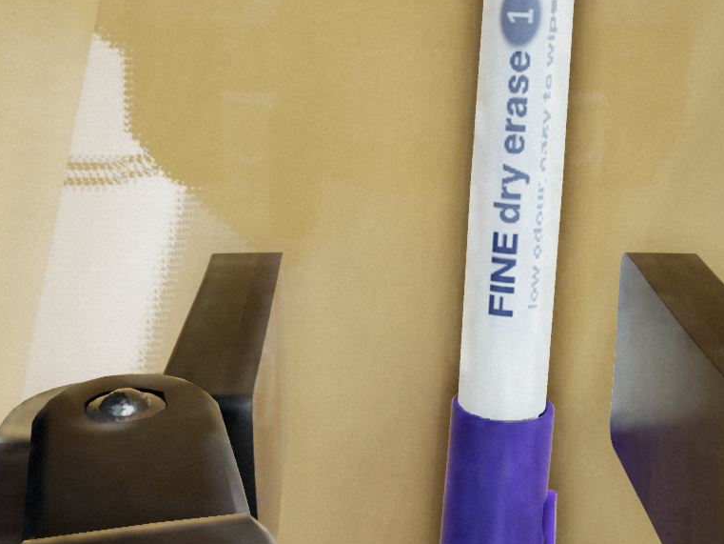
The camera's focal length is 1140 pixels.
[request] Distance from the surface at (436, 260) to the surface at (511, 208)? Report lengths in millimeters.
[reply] 18 millimeters
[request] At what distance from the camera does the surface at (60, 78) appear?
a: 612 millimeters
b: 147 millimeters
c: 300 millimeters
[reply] b
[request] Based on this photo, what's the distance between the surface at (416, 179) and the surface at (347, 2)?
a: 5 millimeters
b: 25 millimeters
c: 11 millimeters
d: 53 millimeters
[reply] b
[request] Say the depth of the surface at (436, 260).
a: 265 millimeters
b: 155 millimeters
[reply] b
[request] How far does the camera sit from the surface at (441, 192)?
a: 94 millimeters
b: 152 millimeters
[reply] b
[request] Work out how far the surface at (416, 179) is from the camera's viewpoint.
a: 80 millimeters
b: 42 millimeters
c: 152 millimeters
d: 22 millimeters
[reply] c
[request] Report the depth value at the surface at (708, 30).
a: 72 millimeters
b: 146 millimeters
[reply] b
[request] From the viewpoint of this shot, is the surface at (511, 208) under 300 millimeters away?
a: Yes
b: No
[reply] a
